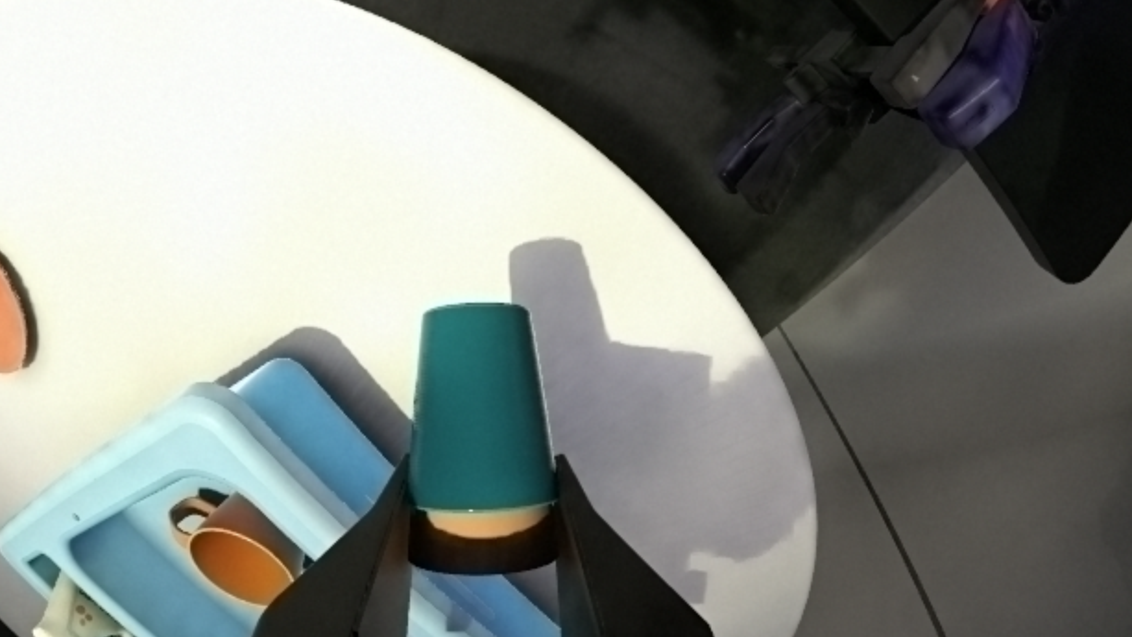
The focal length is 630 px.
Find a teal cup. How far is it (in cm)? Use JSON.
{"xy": [495, 373], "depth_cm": 15.2}
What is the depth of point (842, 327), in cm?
122.1
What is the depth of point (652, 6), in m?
1.201
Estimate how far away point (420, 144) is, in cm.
26.0
